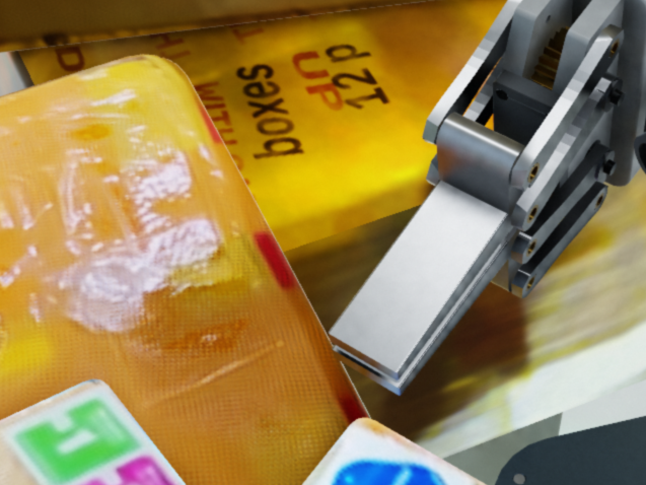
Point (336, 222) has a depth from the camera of 71.5 centimeters.
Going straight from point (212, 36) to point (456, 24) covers 14.5 centimeters.
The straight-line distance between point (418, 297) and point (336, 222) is 33.9 centimeters.
